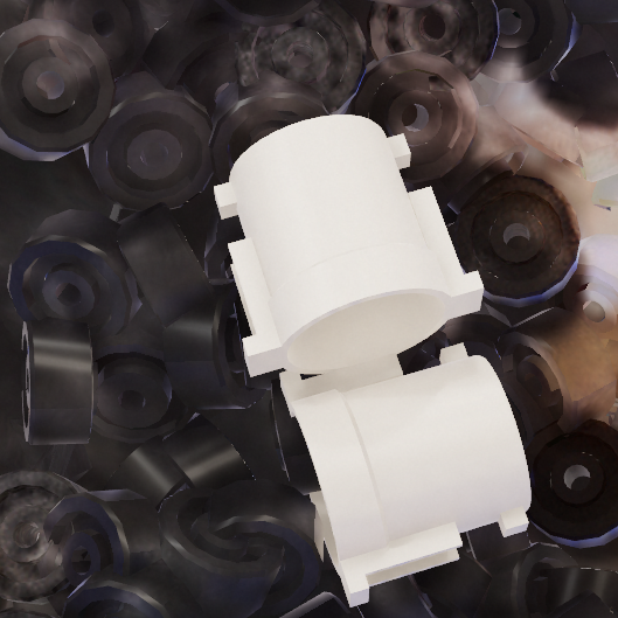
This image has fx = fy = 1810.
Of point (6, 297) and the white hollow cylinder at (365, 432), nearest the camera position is the white hollow cylinder at (365, 432).
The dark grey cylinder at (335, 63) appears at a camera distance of 0.39 meters.
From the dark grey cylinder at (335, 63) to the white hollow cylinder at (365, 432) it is 0.08 meters.
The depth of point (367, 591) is 0.37 meters.
